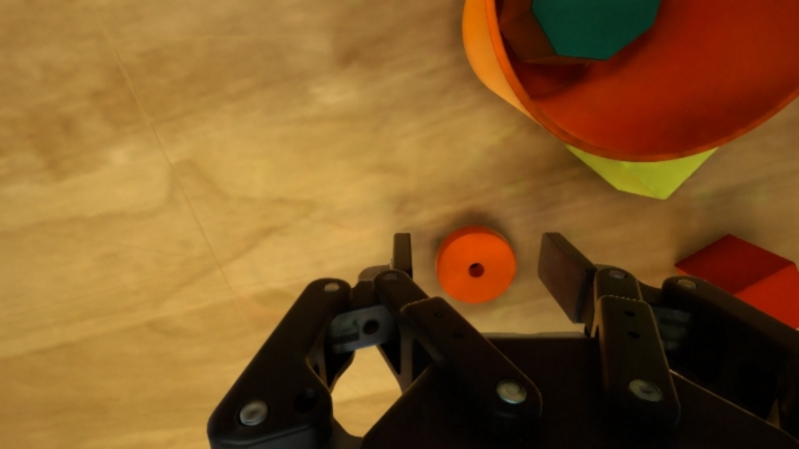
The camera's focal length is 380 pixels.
how far left right up down to get on point [268, 156]
Answer in centimetres.
=> Roughly 9.0 centimeters left and 4.0 centimeters up.
Which side would I find point [368, 86] on relative to my fingers, left or right?
=> Looks like left.
Which direction, up or down in its own view, must the hand go to point right at point [368, 86]?
=> Shift up.
Hey, is point [790, 217] within 40 centimeters of your fingertips right now? True or false?
=> True.
Forward gap along the approach axis between gripper tips and point [268, 156]? Answer in centimetres.
=> 1.1 centimeters ahead.
